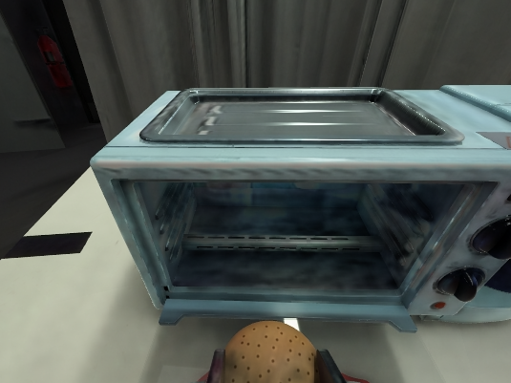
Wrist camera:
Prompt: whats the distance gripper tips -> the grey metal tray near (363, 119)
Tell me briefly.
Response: From the fingertips, the distance to the grey metal tray near (363, 119) comes to 21.6cm.

